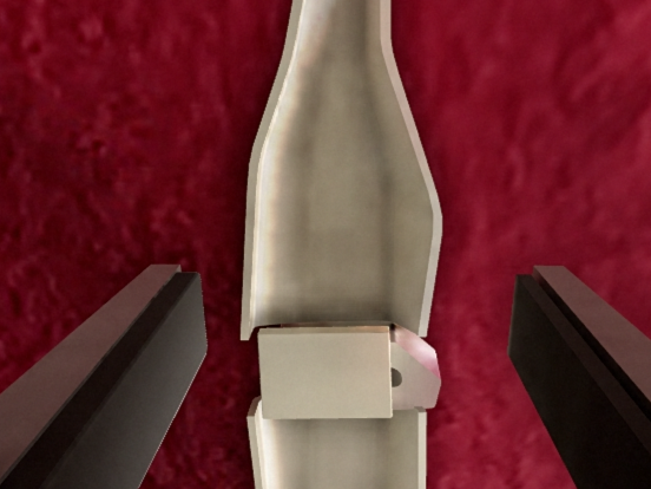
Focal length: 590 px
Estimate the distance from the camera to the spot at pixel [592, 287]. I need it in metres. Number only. 0.105
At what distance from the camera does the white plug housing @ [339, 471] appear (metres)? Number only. 0.115
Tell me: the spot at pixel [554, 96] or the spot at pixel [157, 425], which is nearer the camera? spot at pixel [157, 425]
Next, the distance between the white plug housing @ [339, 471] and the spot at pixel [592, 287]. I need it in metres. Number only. 0.061
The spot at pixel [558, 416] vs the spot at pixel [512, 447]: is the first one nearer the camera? Yes.
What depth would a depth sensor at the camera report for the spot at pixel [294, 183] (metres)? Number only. 0.097
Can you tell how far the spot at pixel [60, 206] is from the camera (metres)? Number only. 0.106
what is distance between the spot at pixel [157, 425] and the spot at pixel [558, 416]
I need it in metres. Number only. 0.043
